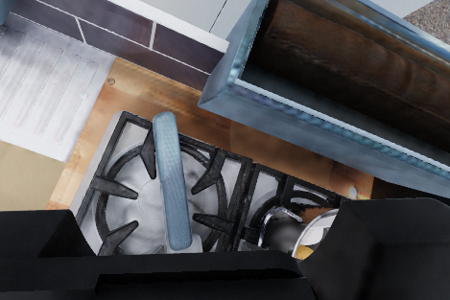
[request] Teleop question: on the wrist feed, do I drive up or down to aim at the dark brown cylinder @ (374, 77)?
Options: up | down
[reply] up
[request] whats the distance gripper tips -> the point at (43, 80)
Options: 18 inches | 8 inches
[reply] 8 inches
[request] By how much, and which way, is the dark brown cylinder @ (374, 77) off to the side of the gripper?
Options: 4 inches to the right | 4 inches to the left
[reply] 4 inches to the right
